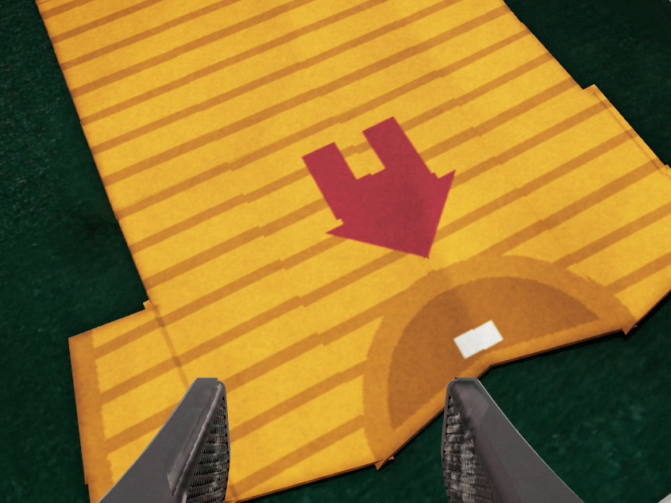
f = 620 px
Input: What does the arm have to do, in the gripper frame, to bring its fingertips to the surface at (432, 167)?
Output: right: 6.9 cm / down: 4.8 cm / forward: 28.5 cm
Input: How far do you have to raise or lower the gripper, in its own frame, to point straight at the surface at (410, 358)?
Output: down: 13.5 cm
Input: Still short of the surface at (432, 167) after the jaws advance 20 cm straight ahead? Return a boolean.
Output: true
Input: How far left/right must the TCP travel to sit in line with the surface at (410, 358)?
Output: right: 4.8 cm
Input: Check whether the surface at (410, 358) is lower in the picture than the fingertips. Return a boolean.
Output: false
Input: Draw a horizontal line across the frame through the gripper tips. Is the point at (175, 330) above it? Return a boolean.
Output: true
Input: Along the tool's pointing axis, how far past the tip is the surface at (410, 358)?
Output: 19.5 cm
